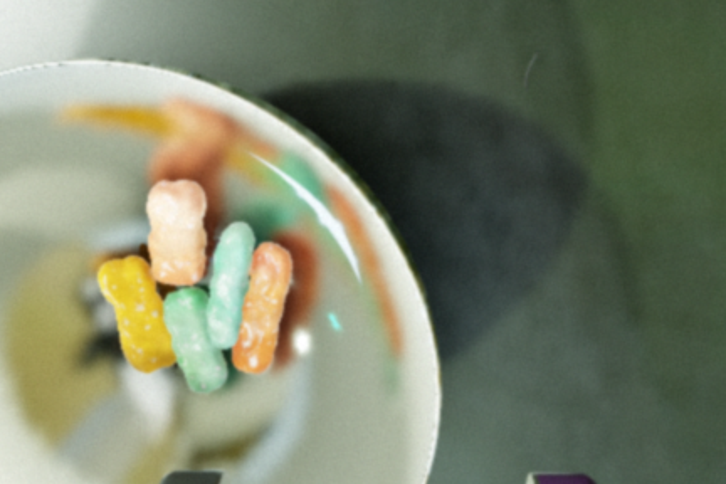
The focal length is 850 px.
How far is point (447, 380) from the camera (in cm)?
22.1
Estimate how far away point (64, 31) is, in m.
0.204
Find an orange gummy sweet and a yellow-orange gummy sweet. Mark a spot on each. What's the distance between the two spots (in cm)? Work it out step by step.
Orange gummy sweet: pixel (257, 350), depth ≈ 21.2 cm
Yellow-orange gummy sweet: pixel (142, 321), depth ≈ 21.2 cm
Offset across the image ≈ 3.0 cm
Depth offset = 21.2 − 21.2 = 0.0 cm
Straight-line distance = √(offset across the image² + depth offset²) = √(3.0² + 0.0²) = 3.0 cm
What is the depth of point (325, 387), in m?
0.212
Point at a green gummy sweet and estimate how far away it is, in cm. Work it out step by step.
Pixel: (224, 313)
Edges: (221, 347), (238, 221)
Size in the image = √((238 − 221)² + (347 − 221)²) = 127 px
Real size ≈ 3.3 cm
Depth = focal length × real size ÷ size in the image = 850 × 3.3 ÷ 127 = 22.1 cm
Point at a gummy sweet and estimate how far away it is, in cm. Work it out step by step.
Pixel: (177, 251)
Edges: (151, 232), (204, 232)
Size in the image = 204 − 151 = 53 px
Real size ≈ 1.2 cm
Depth = focal length × real size ÷ size in the image = 850 × 1.2 ÷ 53 = 19.2 cm
